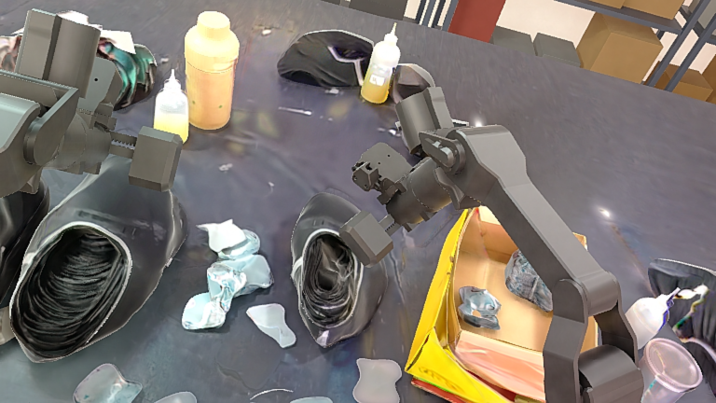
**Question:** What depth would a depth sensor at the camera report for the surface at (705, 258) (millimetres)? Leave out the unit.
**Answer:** 1241

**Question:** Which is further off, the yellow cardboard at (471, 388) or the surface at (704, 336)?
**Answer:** surface at (704, 336)

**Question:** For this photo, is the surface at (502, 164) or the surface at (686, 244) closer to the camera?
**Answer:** surface at (502, 164)

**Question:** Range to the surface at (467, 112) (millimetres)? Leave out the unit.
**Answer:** 1455

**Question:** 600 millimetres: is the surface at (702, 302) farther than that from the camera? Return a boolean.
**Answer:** True

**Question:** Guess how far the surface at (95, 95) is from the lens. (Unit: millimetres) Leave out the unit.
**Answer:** 565

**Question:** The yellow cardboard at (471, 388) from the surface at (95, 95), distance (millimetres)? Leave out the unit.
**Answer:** 609

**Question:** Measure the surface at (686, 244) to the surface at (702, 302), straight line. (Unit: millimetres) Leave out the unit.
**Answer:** 239

